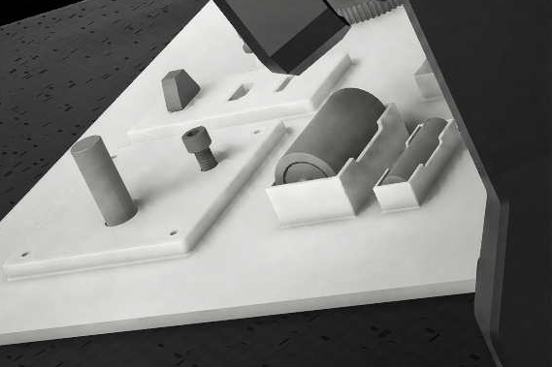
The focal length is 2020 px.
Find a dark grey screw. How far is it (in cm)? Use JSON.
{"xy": [204, 155], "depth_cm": 96.9}
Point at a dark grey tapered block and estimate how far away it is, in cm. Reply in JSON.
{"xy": [174, 88], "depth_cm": 105.8}
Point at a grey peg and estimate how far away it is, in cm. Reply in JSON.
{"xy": [115, 197], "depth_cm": 95.3}
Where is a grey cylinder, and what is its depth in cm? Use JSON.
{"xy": [418, 146], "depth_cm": 87.8}
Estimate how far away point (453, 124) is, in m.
0.894
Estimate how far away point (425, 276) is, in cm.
80.2
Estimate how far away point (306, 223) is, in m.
0.891
